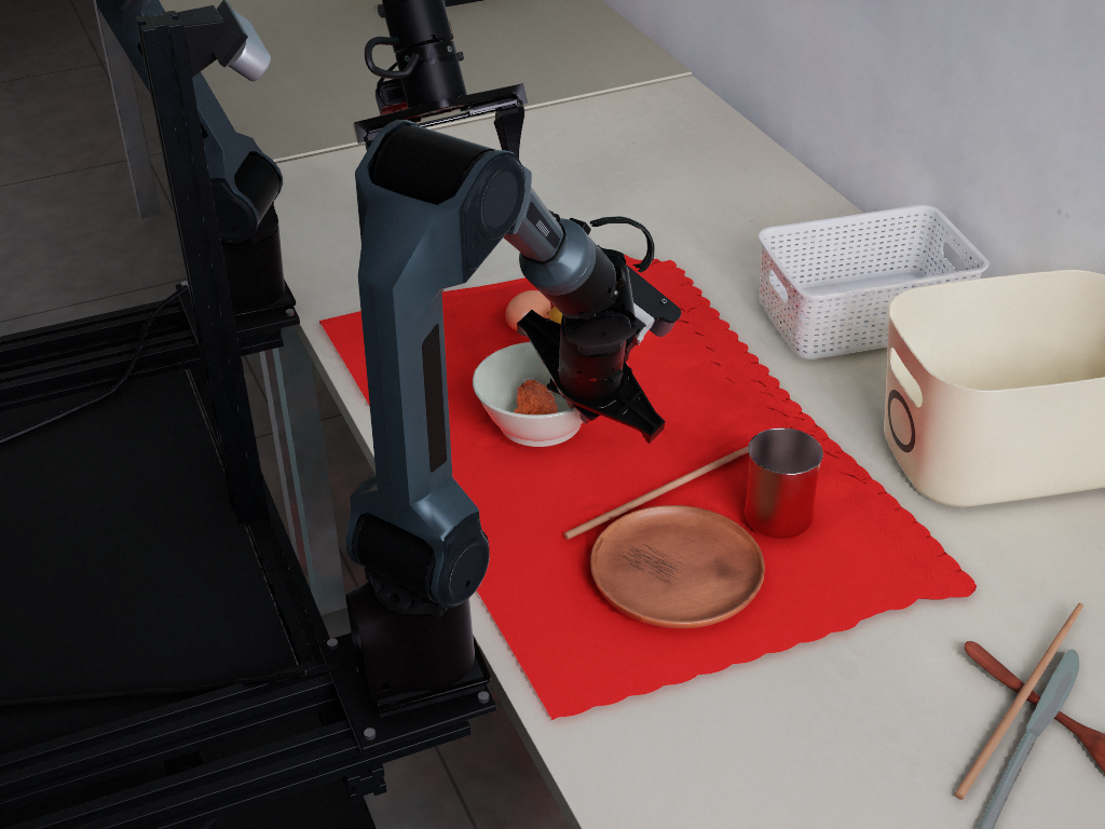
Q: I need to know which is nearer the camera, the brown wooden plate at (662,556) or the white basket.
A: The brown wooden plate, it seems.
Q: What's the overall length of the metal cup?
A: It comes to about 0.10 m.
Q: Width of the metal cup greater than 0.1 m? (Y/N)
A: N
